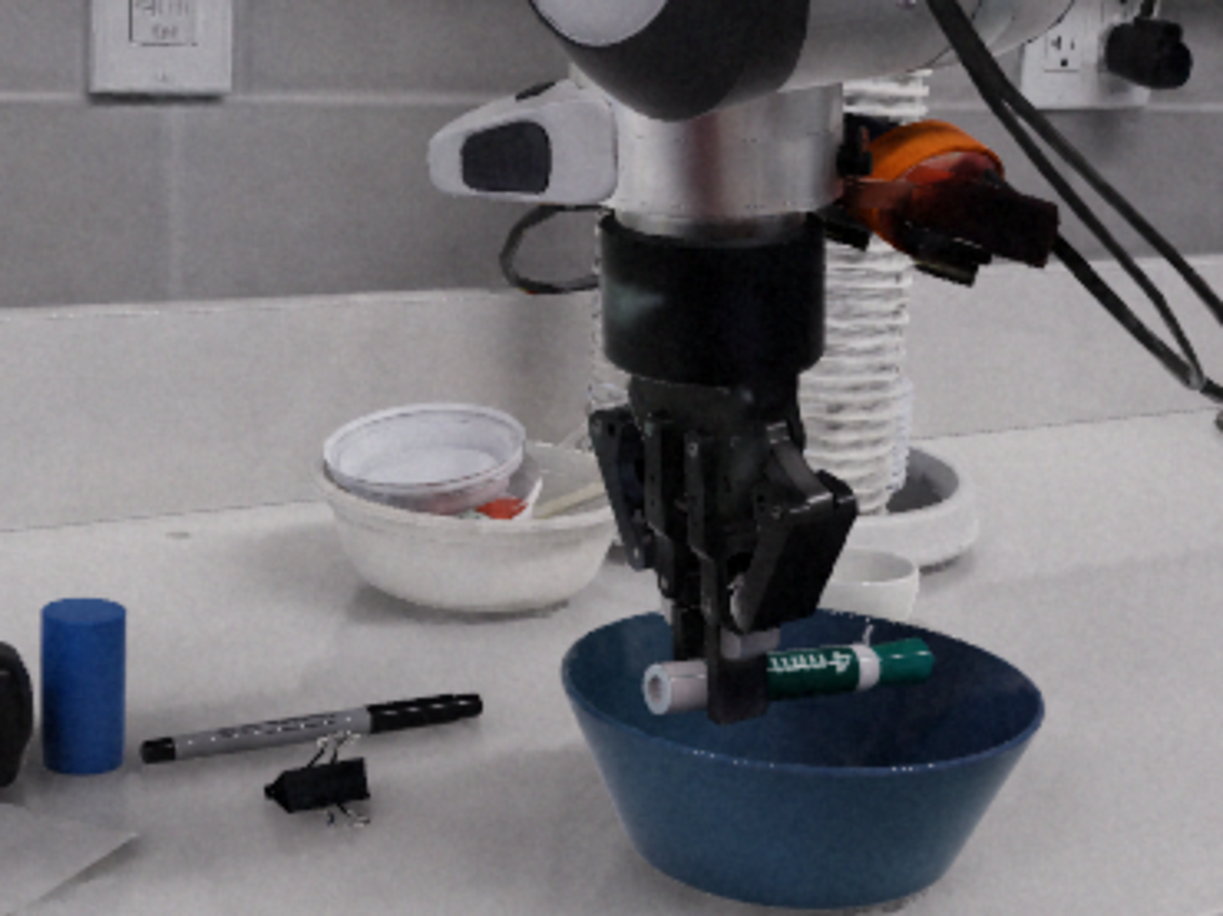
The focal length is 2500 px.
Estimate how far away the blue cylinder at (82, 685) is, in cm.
91.3
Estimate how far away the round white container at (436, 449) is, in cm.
116.2
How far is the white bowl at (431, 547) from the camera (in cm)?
113.3
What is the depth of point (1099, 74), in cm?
159.7
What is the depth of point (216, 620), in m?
1.104
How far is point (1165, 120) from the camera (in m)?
1.657
